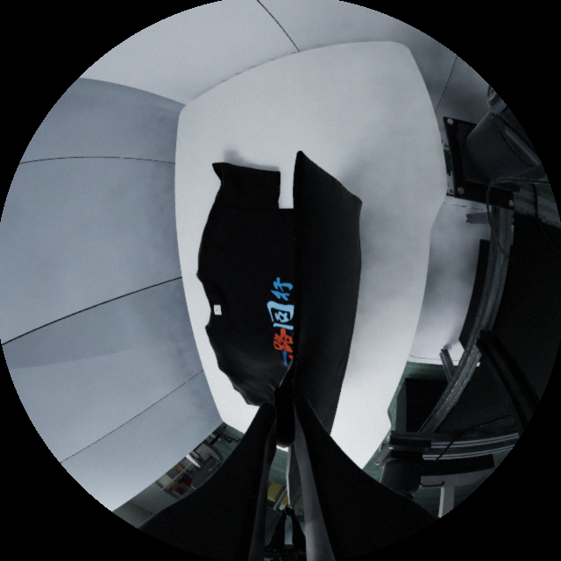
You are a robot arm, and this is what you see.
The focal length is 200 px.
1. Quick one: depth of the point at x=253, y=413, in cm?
55.5 centimeters
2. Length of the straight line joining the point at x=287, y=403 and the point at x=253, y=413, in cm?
63.4 centimeters
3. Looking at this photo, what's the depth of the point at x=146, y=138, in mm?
391 millimeters
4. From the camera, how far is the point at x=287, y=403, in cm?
6.8 centimeters
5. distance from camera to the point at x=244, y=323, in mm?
436 millimeters
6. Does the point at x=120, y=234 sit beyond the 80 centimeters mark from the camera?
no
